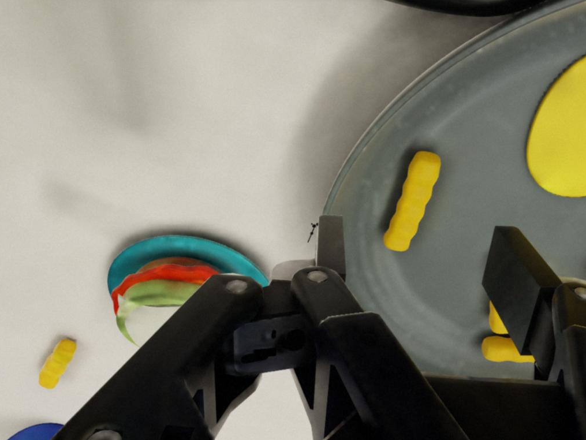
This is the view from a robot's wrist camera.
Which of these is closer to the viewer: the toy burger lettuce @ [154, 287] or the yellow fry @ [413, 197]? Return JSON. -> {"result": "yellow fry"}
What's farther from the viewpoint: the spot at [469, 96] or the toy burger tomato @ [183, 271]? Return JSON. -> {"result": "toy burger tomato @ [183, 271]"}
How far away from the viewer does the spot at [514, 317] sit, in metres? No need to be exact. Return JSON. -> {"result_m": 0.14}
